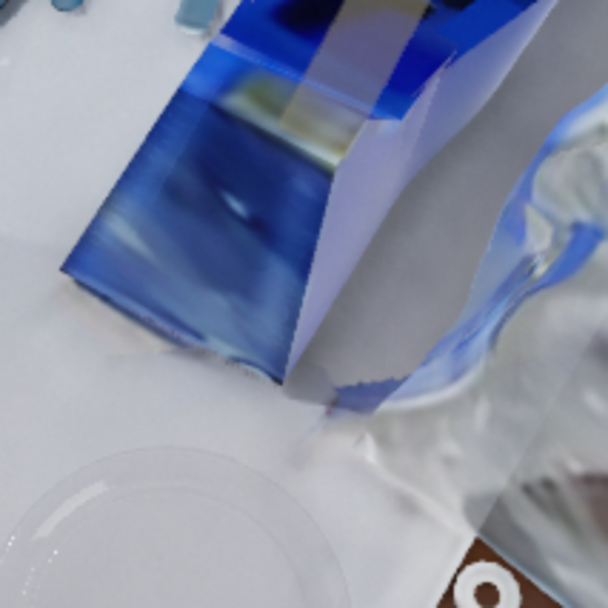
From the lens, point (x=286, y=21) is about 8.5 in away.
The estimated depth of point (x=235, y=21) from the camera is 8.4 in.
Looking through the camera, point (x=435, y=55) is about 8.7 in away.
